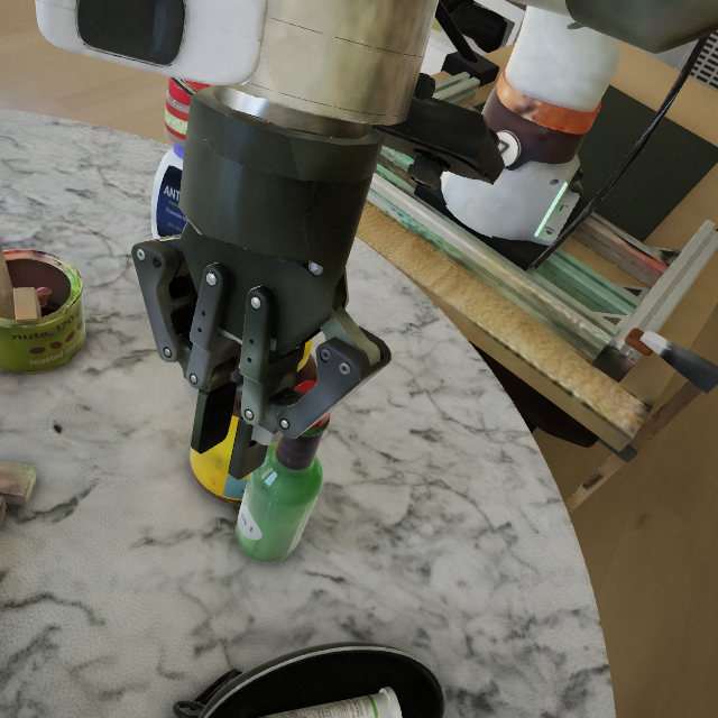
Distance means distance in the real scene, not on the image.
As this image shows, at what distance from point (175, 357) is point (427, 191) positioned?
584 millimetres

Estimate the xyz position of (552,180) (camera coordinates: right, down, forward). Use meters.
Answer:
(0.228, -0.210, 0.761)

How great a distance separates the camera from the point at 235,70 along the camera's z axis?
203 mm

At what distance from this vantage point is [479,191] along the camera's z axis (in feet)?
2.554

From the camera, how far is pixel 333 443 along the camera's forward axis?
566mm

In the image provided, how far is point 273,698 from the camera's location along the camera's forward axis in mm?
417

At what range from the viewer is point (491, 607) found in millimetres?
505

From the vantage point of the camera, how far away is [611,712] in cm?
47.6

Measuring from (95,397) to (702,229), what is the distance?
889 mm

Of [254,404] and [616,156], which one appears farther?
[616,156]

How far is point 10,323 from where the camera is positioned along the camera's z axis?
1.603 feet

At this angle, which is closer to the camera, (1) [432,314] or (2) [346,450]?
(2) [346,450]

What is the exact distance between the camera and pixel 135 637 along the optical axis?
0.426 meters

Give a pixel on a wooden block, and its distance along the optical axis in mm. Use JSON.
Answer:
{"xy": [22, 310], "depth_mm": 485}

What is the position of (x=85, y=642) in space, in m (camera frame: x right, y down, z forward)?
(-0.176, 0.182, 0.417)

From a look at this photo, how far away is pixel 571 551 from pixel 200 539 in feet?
1.026

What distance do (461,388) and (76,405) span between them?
35.5 centimetres

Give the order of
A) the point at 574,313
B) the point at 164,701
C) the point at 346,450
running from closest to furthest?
the point at 164,701 → the point at 346,450 → the point at 574,313
